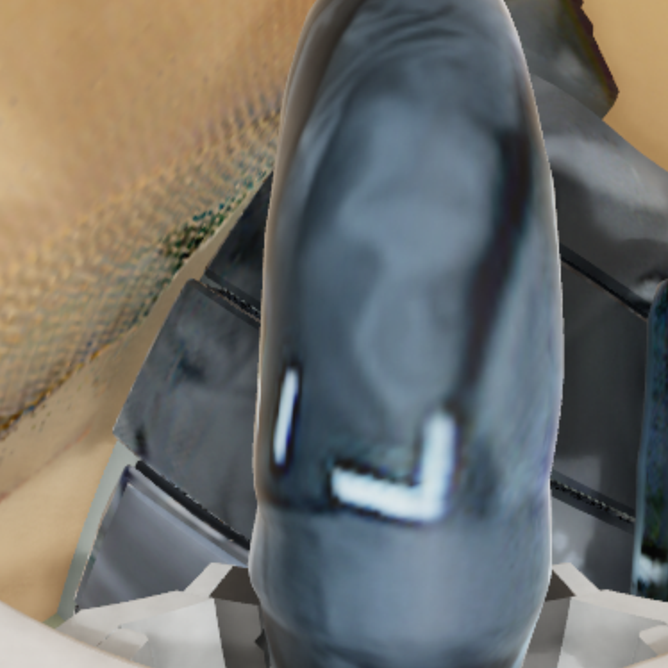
| the spot at (95, 400) camera depth | 14.4 cm |
| the spot at (125, 288) camera depth | 13.0 cm |
| the spot at (249, 370) camera depth | 12.7 cm |
| the spot at (233, 109) camera depth | 12.4 cm |
| the spot at (300, 188) camera depth | 6.0 cm |
| the spot at (211, 97) camera depth | 11.1 cm |
| the spot at (163, 167) distance from lens | 11.3 cm |
